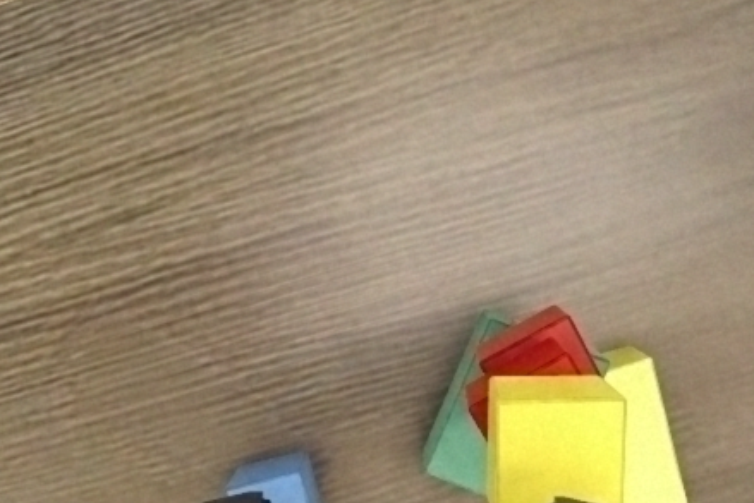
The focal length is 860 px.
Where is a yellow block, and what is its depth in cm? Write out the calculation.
Position in the image: (543, 452)
Opposite edges: (487, 454), (624, 454)
Span in the image = 624 - 487 = 137 px
Real span: about 3.2 cm
Distance = focal length * real span / span in the image = 860 * 3.2 / 137 = 20.1 cm
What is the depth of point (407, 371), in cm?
33.2
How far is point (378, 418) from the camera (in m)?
0.34
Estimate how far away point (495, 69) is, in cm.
31.3
